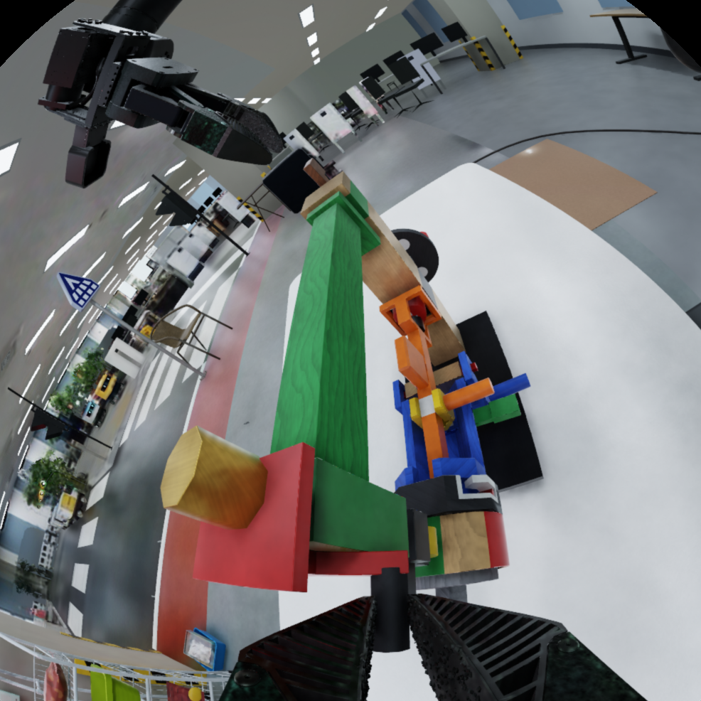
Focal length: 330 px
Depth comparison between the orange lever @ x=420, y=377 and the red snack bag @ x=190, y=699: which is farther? the red snack bag
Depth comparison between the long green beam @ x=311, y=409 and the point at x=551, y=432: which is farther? the point at x=551, y=432
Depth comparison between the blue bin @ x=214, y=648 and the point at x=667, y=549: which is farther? the blue bin @ x=214, y=648
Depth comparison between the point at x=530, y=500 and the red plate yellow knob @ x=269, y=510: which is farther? the point at x=530, y=500
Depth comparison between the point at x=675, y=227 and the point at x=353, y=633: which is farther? the point at x=675, y=227
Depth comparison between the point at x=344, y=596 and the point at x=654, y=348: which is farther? the point at x=344, y=596
